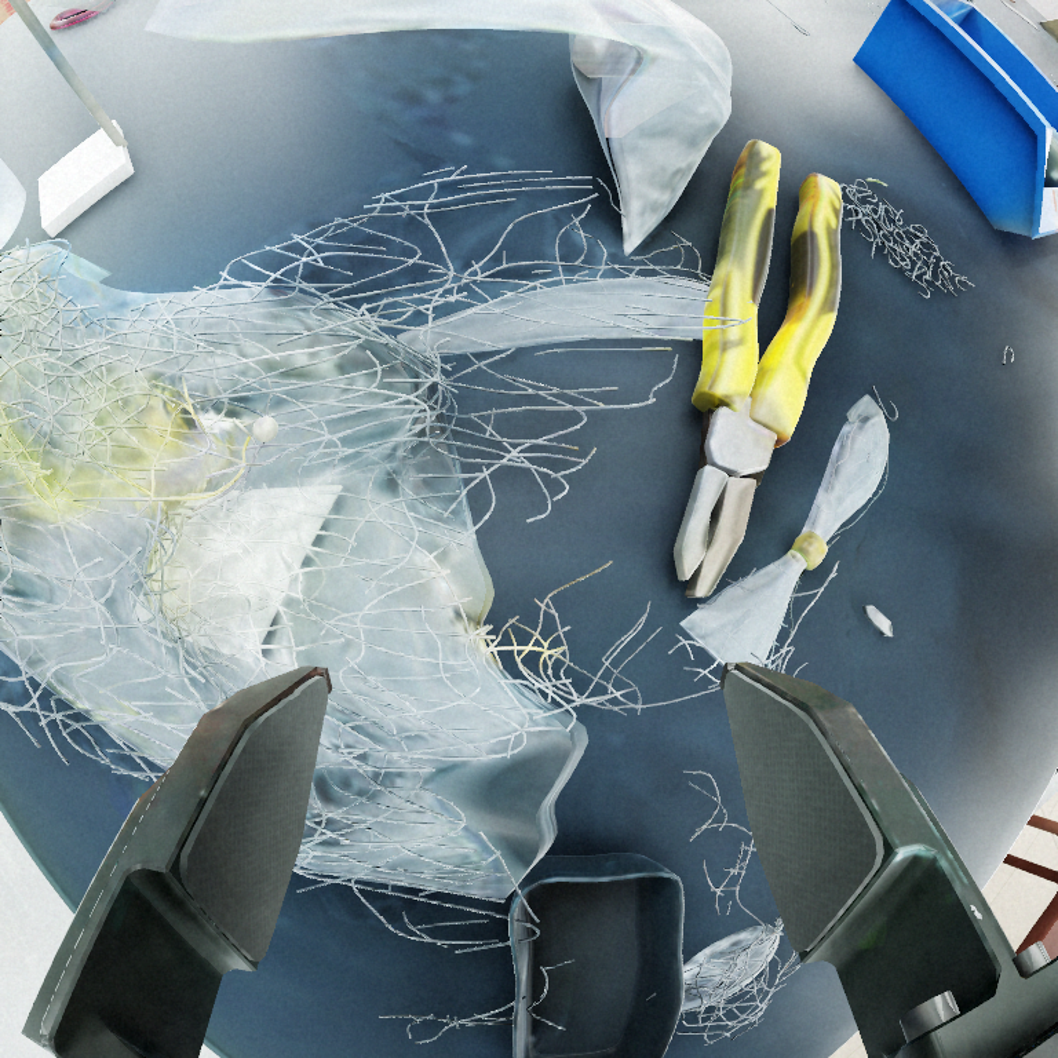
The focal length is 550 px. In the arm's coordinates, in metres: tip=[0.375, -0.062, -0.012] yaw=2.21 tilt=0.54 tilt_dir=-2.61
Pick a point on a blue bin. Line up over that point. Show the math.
Blue bin: pixel (1000, 148)
Going straight down, the gripper lands at: (516, 648)
Offset right in the image ≈ 0.281 m
Offset up in the image ≈ 0.261 m
Image right, in the arm's axes = (cos(yaw), sin(yaw)) = (cos(2.21), sin(2.21)) = (-0.597, 0.803)
Image up, in the arm's axes = (-sin(yaw), cos(yaw)) = (-0.803, -0.597)
Move = offset right × image right + offset up × image up = 0.281 × (-0.597, 0.803) + 0.261 × (-0.803, -0.597) = (-0.377, 0.070) m
New position = tip + move = (0.375, -0.062) + (-0.377, 0.070) = (-0.002, 0.008) m
Distance to move = √((-0.377)² + 0.070²) = 0.383 m
Lined up to begin with (within 0.02 m)? 0.383 ≥ 0.02, so no
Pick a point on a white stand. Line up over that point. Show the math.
White stand: pixel (70, 182)
Going straight down, the gripper lands at: (516, 648)
Offset right in the image ≈ -0.236 m
Offset up in the image ≈ 0.218 m
Image right, in the arm's axes = (cos(yaw), sin(yaw)) = (cos(2.21), sin(2.21)) = (-0.597, 0.803)
Image up, in the arm's axes = (-sin(yaw), cos(yaw)) = (-0.803, -0.597)
Move = offset right × image right + offset up × image up = -0.236 × (-0.597, 0.803) + 0.218 × (-0.803, -0.597) = (-0.034, -0.320) m
New position = tip + move = (0.375, -0.062) + (-0.034, -0.320) = (0.341, -0.382) m
Distance to move = √((-0.034)² + (-0.320)²) = 0.322 m
Lined up to begin with (within 0.02 m)? 0.322 ≥ 0.02, so no
